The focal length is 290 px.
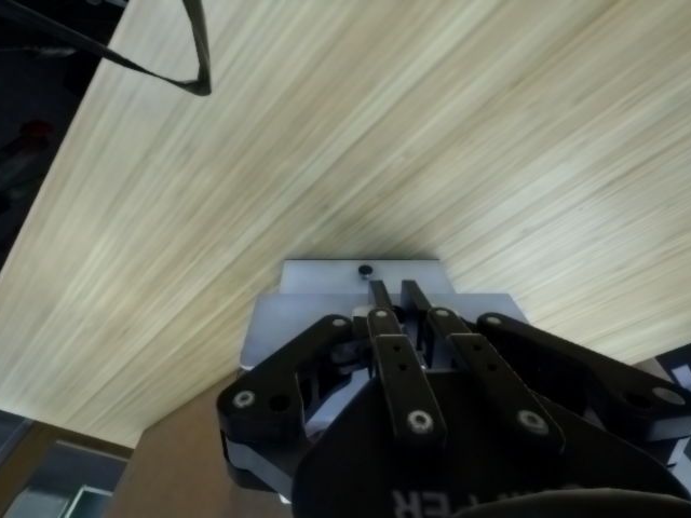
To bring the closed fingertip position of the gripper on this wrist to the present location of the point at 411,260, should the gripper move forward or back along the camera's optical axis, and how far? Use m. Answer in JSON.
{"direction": "forward", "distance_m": 0.140}

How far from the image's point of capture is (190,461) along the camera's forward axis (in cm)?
34.8

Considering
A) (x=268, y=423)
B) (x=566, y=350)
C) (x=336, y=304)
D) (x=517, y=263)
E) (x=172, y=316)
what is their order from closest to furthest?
(x=268, y=423), (x=566, y=350), (x=336, y=304), (x=517, y=263), (x=172, y=316)

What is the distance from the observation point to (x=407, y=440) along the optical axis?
6.4cm

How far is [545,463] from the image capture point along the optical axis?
0.213 ft

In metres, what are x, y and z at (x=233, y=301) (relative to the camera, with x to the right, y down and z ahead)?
(-0.131, 0.050, 0.338)

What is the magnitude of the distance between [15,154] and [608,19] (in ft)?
1.944

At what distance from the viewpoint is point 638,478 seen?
0.064 m

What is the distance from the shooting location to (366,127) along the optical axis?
23.4 centimetres

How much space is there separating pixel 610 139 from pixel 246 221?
0.317 metres

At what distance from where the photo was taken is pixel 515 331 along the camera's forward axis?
0.112m

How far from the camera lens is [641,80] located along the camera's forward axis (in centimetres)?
22.6

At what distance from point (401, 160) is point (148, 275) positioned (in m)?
0.285

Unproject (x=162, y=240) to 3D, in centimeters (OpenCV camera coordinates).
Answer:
(-18.2, -1.9, 28.4)

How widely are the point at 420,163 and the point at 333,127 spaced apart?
7.9 cm

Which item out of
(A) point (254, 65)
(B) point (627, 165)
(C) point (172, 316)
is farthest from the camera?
(C) point (172, 316)

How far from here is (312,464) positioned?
0.212 ft

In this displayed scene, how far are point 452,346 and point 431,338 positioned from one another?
0.085 feet

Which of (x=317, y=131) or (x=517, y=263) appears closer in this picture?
(x=317, y=131)

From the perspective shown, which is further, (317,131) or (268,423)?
(317,131)

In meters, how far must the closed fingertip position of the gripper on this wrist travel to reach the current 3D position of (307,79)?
0.166

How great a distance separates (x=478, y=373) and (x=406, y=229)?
217 mm

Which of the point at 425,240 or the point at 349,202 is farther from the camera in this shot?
the point at 425,240

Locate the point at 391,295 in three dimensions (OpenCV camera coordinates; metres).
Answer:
(0.029, 0.023, 0.189)

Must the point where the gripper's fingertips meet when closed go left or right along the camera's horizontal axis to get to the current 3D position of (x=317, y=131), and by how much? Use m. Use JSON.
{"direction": "left", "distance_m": 0.048}

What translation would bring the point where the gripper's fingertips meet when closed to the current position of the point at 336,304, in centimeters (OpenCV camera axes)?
(-3.2, 0.7, 1.0)

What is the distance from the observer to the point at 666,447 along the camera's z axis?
0.078 meters
